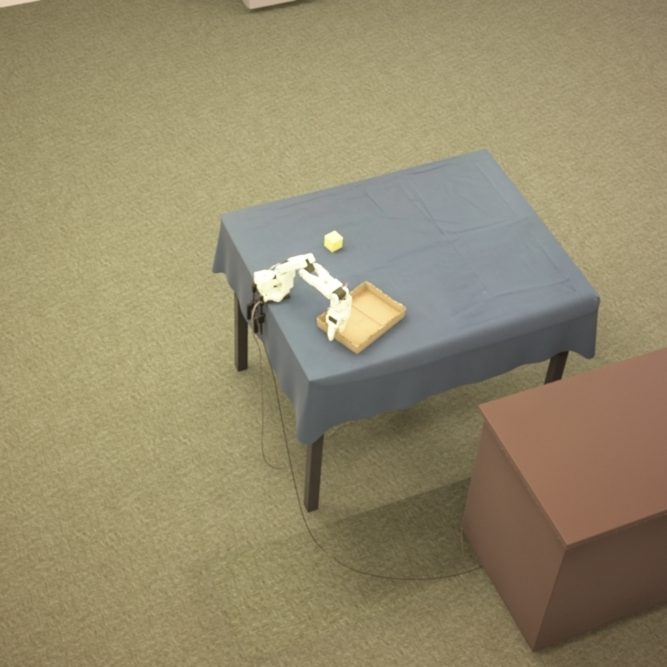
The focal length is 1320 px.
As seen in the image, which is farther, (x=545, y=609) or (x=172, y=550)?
(x=172, y=550)

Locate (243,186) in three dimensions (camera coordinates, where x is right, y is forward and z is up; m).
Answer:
(-0.378, 5.564, 0.620)

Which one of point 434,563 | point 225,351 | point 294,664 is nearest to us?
point 294,664

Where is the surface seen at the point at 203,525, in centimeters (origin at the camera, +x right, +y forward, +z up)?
(-43.3, 439.7, -64.2)

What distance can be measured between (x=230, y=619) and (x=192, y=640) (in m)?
0.14

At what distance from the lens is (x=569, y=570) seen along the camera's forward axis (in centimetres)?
377.3

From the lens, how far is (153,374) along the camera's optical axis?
483.3 cm

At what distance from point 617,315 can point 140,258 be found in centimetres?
189.3

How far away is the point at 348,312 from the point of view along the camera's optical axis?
3926 millimetres

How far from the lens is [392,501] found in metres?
4.51

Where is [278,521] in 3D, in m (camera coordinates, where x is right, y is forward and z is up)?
(-0.185, 4.425, -0.631)

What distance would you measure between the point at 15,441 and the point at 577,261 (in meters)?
2.33

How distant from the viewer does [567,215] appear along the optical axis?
5545 mm

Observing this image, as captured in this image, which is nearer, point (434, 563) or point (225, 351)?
point (434, 563)

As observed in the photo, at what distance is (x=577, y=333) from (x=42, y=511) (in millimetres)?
1863

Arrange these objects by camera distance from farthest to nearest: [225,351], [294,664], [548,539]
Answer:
[225,351] > [294,664] > [548,539]

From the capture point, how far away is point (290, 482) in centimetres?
453.5

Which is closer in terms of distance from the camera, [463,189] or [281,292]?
[281,292]

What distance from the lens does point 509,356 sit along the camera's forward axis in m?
4.19

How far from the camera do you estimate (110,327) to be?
4.98 metres

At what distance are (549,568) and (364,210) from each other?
135.1 centimetres

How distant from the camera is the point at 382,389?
4027 mm

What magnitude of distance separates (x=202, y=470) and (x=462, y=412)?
96.8 cm
